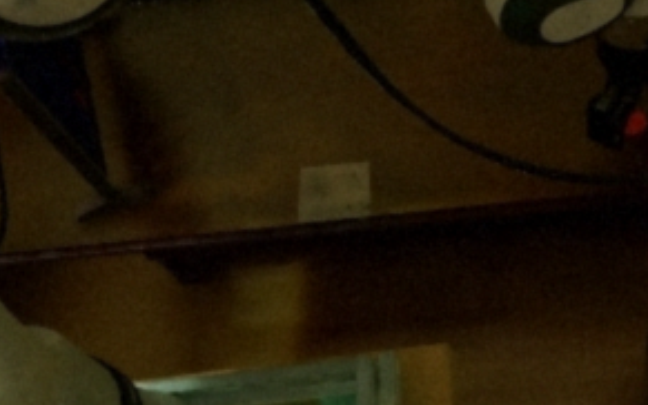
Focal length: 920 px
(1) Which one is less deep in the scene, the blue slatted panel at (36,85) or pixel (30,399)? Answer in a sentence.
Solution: Pixel (30,399) is nearer.
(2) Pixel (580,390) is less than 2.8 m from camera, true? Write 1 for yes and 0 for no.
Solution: 1
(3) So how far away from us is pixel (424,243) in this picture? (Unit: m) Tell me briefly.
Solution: 1.84 m from the camera.
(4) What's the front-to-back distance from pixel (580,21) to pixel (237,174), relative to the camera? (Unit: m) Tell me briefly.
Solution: About 0.38 m further away.
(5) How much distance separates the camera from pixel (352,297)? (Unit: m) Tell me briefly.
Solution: Around 1.82 m.
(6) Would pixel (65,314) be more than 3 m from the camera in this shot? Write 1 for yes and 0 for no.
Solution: 0
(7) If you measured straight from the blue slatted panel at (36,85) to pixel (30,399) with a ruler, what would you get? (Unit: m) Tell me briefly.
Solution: Just about 0.44 m.
